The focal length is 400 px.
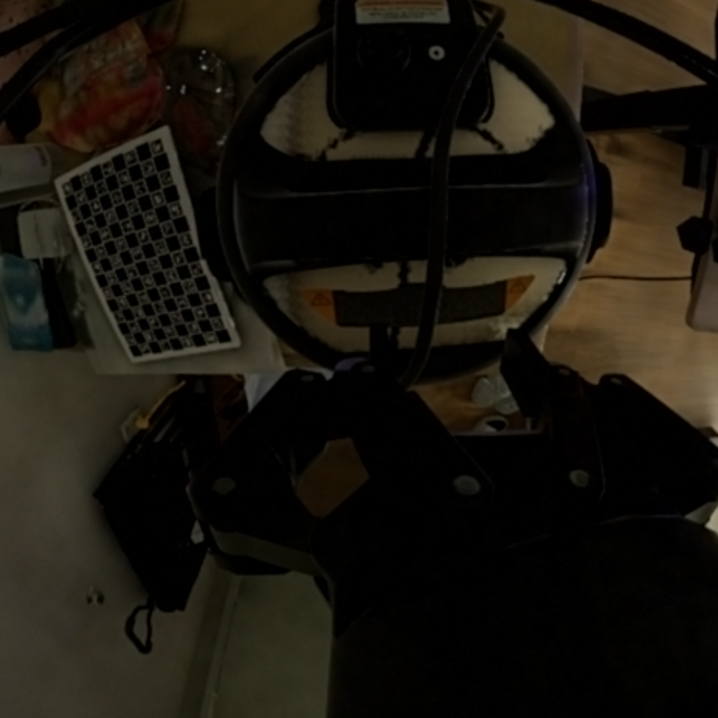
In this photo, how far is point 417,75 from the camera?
168 millimetres

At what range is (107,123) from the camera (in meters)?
0.375

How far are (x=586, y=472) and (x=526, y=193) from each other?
13.9cm

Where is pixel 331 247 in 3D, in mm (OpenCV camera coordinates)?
(-13, -51, 178)

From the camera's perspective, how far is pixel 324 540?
0.070 meters

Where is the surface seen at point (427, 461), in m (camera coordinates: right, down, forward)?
(0.014, 0.021, 0.079)

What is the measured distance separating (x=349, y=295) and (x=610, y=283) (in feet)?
4.631

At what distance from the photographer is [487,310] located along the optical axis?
240mm

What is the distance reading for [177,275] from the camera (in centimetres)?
47.0

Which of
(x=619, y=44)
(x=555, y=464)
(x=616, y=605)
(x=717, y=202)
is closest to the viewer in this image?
(x=616, y=605)

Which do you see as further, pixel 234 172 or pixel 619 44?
pixel 619 44

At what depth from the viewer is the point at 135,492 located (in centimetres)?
85.4

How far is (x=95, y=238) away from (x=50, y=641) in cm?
83.8

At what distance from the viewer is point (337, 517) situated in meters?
0.074

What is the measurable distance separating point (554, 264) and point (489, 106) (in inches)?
4.18

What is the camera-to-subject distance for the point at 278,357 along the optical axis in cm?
55.9

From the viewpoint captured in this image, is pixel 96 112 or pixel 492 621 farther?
pixel 96 112
